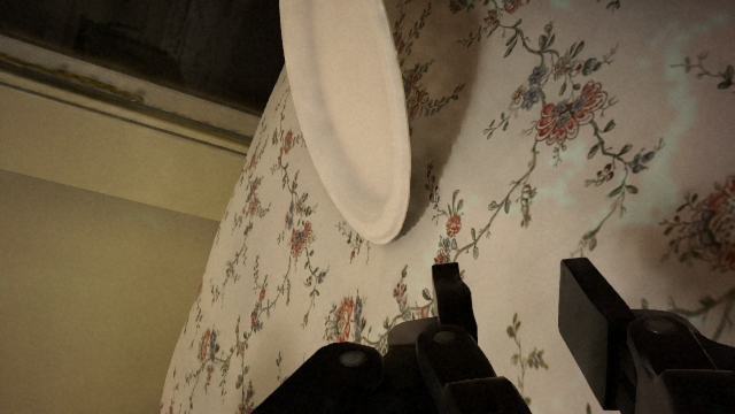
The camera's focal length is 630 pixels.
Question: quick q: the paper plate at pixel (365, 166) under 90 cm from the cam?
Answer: yes

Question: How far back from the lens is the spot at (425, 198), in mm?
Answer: 422 mm.

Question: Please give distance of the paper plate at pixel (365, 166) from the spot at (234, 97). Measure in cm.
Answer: The distance is about 57.6 cm.

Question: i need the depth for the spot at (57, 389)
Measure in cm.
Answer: Close to 104.0 cm.

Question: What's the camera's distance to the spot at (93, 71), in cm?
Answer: About 91.6 cm from the camera.

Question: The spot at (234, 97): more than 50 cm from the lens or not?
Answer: yes

